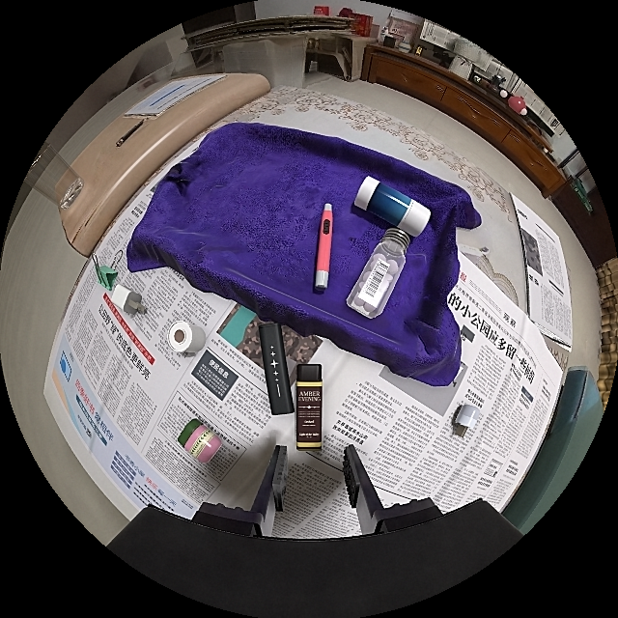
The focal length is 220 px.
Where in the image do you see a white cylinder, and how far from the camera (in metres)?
(186, 332), 0.169 metres

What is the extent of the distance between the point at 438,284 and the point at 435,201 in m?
0.119

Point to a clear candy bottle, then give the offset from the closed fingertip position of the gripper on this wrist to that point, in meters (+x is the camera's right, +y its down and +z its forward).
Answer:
(381,276), offset (0.056, -0.127, 0.051)

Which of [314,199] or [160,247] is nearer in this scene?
[160,247]

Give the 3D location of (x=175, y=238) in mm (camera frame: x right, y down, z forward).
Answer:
(-138, -73, 184)

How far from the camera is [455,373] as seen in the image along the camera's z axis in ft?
0.593

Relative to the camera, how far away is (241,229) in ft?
0.698

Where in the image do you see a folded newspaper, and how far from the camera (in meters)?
(544, 246), 0.225 meters

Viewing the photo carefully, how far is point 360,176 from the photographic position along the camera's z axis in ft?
0.751

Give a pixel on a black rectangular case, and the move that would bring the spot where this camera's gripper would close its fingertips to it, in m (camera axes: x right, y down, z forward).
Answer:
[281, 380], offset (-0.028, -0.038, 0.060)

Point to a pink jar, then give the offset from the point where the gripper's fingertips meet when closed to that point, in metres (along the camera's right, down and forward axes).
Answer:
[199,442], offset (-0.104, 0.022, 0.034)

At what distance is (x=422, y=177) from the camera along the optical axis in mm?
199

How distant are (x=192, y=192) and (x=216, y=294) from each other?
142 mm

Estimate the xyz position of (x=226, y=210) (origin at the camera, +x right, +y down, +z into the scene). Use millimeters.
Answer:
(-95, -113, 219)

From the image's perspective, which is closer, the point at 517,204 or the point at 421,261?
the point at 421,261

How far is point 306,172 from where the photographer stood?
232 mm

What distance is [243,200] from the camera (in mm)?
223

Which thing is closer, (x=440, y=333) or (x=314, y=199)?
(x=440, y=333)

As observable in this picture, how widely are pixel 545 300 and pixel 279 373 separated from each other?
1.387 ft

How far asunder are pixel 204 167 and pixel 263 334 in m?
0.238

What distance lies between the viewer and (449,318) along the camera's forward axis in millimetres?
162

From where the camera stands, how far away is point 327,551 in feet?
0.117
